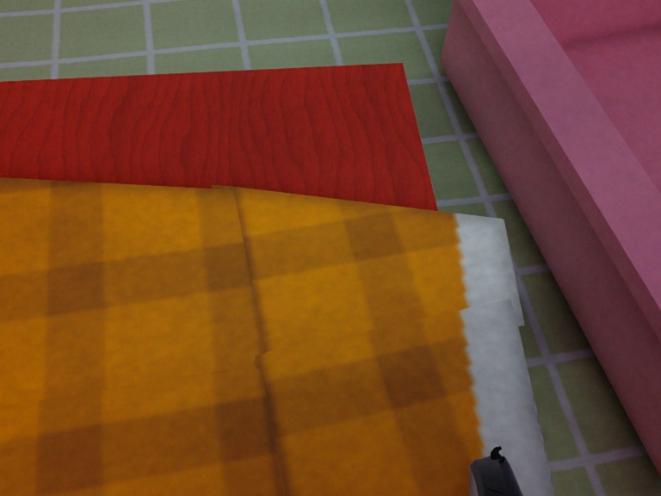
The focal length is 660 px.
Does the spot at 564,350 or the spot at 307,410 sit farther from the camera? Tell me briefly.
The spot at 564,350, by depth.
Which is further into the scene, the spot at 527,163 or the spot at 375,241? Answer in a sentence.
My answer is the spot at 527,163.
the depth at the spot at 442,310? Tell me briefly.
6.7 inches from the camera.
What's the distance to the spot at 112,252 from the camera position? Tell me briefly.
Around 6.8 inches.
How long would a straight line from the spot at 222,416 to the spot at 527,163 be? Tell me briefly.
Approximately 6.9 inches.
